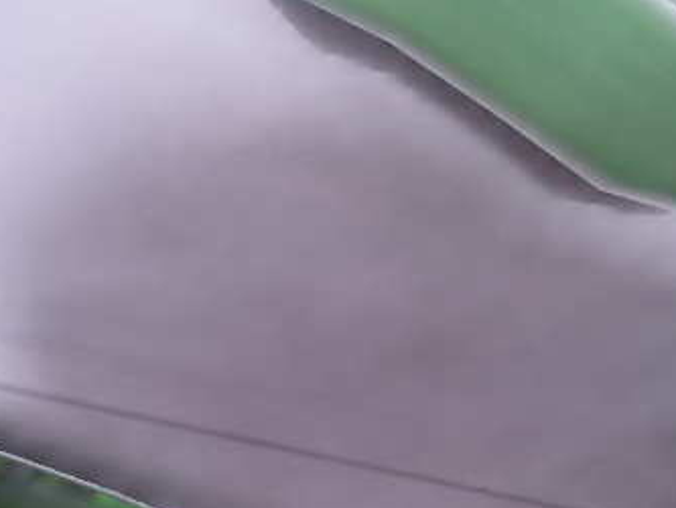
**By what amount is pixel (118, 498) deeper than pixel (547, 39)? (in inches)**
around 3.0 in

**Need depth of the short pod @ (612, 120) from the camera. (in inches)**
around 1.7 in

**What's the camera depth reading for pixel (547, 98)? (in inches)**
around 1.7 in

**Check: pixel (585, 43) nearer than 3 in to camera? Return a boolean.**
true

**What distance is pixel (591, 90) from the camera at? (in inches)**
around 1.7 in

